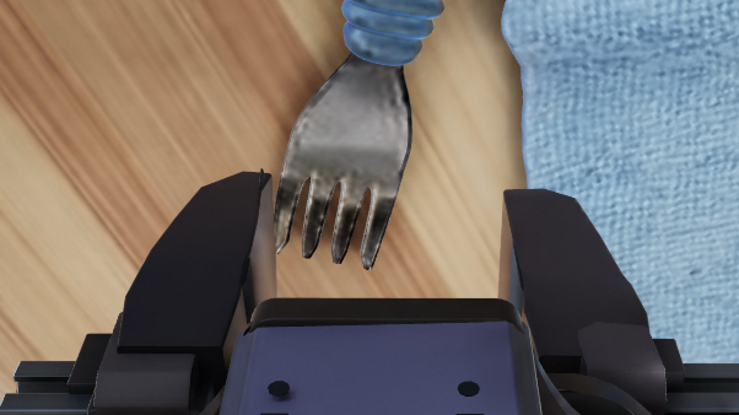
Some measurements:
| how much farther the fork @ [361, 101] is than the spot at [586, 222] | 0.055 m |
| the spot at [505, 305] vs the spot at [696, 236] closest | the spot at [505, 305] |
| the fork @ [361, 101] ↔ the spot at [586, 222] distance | 0.069 m |
